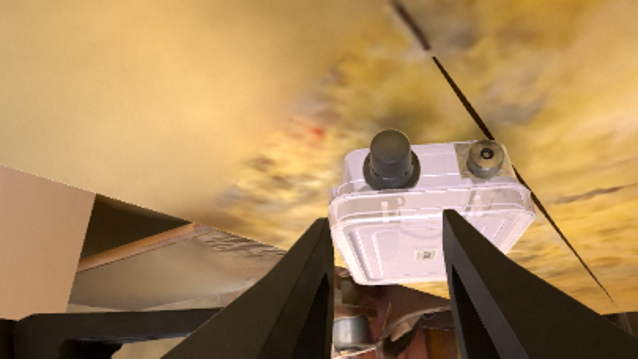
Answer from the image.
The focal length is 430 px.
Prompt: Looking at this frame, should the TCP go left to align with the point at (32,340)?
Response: yes

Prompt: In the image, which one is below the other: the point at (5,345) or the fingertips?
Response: The point at (5,345).

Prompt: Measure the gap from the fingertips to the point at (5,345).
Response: About 6 inches.

